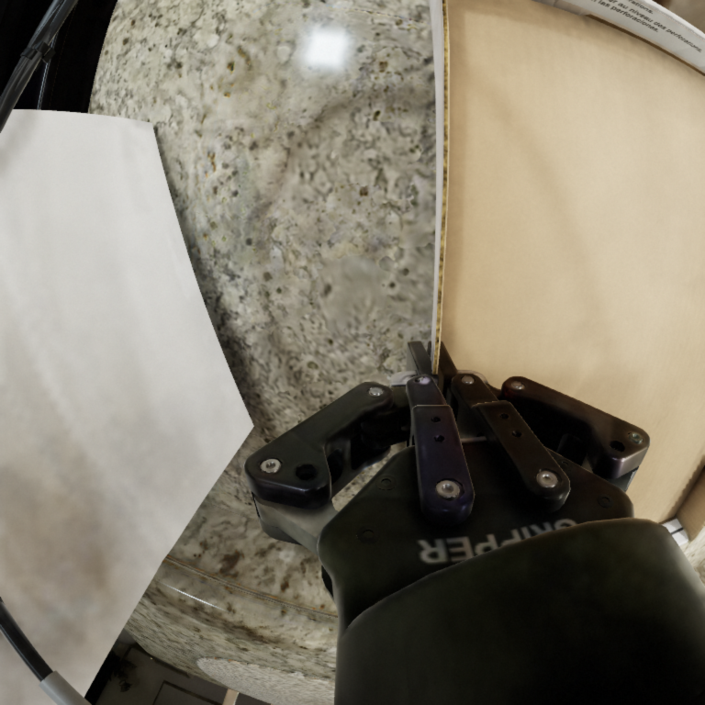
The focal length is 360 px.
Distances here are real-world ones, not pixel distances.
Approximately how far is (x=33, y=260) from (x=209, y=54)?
0.175 m

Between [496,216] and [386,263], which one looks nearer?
[496,216]

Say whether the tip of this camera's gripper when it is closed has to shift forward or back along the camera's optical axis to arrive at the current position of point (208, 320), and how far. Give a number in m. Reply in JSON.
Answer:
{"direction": "forward", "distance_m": 0.047}

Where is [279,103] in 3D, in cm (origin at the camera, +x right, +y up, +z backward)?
(-4.4, 15.0, -17.4)

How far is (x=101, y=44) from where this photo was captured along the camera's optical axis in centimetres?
74.2

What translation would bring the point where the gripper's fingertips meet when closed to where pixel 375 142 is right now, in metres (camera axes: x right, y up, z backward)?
(-0.022, 0.124, -0.006)

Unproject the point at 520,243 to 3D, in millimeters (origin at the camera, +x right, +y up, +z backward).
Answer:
(80, 52, -151)

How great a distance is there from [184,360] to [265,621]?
21.7 cm

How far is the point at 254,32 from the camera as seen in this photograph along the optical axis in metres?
0.154

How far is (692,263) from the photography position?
144mm

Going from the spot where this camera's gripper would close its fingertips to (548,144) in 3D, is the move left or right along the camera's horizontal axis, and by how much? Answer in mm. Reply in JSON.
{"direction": "right", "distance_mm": 58}

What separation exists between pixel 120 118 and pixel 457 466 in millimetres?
253

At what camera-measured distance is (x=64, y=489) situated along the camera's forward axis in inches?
3.81

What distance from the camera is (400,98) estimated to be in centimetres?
16.5

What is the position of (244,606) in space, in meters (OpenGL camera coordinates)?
(-0.088, -0.207, -0.229)

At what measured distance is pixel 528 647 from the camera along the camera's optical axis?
0.026 m

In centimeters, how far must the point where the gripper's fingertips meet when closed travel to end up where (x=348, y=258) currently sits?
8.0

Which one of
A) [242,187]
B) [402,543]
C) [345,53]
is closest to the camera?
[402,543]

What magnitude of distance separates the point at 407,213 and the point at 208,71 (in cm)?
16.5

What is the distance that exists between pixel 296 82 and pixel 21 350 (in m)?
0.199

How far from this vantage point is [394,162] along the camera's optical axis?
0.182m

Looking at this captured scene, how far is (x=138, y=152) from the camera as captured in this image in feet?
0.553

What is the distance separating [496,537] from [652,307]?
0.188 m

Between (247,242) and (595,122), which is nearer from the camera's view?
(595,122)

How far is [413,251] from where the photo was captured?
0.660ft

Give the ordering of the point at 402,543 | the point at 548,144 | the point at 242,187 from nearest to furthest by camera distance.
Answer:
1. the point at 402,543
2. the point at 548,144
3. the point at 242,187

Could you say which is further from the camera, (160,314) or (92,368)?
(160,314)
